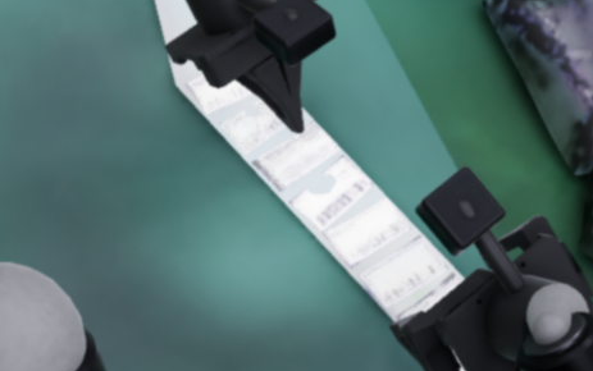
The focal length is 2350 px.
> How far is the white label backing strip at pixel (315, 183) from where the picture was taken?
173 cm
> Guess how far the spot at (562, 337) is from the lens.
143 cm
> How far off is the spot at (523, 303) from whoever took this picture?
150 cm
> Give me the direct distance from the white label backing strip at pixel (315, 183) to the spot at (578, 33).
23 cm
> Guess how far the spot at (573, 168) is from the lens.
175 cm
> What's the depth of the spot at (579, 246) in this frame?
172 cm
